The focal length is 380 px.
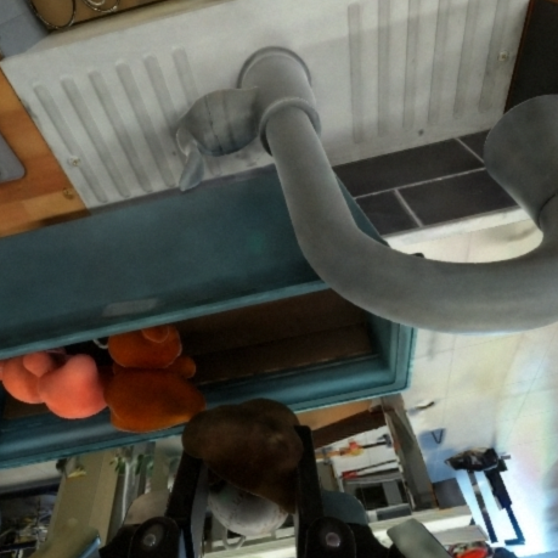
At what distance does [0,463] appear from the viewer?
221mm

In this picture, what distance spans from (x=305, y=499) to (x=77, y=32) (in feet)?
1.11

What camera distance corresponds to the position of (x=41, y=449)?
22.1 centimetres

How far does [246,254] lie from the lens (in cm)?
18.1

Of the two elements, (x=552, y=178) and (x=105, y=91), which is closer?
(x=552, y=178)

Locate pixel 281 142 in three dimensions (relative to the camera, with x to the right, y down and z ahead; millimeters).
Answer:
(1, -61, 172)

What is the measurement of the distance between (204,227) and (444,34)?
19.9cm

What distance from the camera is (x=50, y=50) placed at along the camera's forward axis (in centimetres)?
22.8

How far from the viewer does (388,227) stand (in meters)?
0.24

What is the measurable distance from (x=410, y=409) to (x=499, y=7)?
184.4 centimetres

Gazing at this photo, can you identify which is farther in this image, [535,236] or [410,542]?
[535,236]

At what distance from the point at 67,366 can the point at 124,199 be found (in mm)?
154

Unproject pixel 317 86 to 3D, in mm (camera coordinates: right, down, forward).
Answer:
(26, -129, 262)

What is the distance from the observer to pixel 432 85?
0.27 meters

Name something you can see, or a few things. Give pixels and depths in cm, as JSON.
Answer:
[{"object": "gray faucet lever", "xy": [215, 130], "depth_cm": 21.0}, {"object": "gray faucet spout", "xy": [541, 291], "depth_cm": 9.5}]

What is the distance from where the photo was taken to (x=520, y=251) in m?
1.20

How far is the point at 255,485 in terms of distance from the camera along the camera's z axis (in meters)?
0.12

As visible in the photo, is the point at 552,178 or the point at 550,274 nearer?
the point at 550,274
